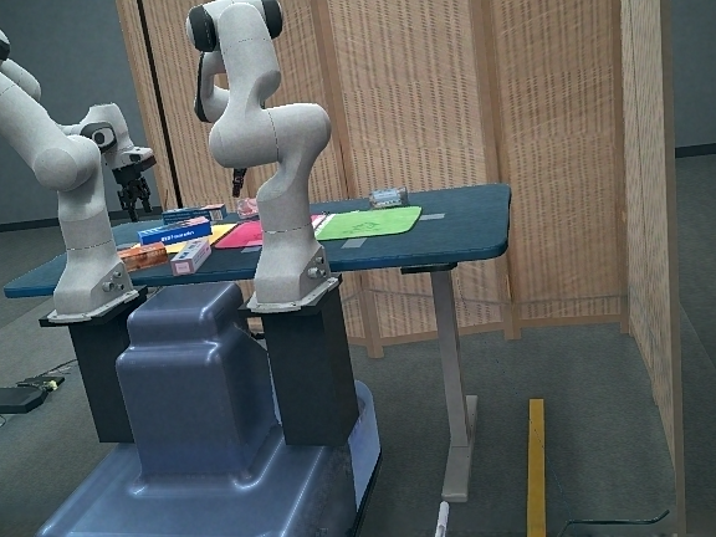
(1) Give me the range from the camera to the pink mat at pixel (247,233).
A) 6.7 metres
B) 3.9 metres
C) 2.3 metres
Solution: C) 2.3 metres
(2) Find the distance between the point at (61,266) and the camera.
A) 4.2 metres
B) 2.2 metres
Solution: B) 2.2 metres
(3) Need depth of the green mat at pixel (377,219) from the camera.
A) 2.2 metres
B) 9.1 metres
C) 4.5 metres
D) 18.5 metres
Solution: A) 2.2 metres
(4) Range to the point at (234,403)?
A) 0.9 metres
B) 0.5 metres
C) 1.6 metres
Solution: C) 1.6 metres
